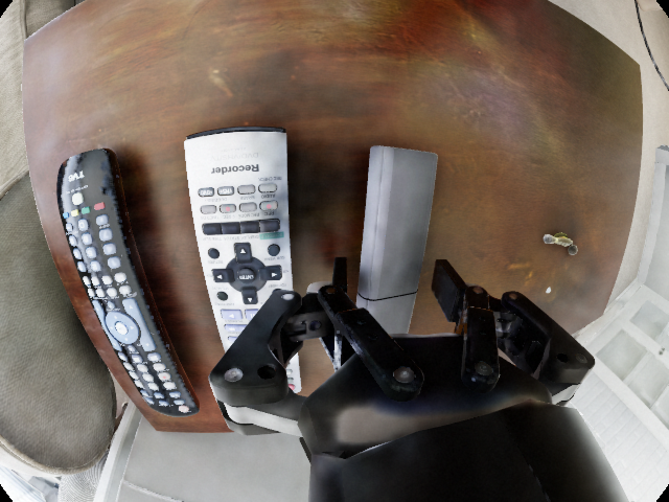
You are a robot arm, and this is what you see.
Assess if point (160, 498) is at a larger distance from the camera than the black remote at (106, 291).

yes

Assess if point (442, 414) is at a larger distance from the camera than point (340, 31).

no

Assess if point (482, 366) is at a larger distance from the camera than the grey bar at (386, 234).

no

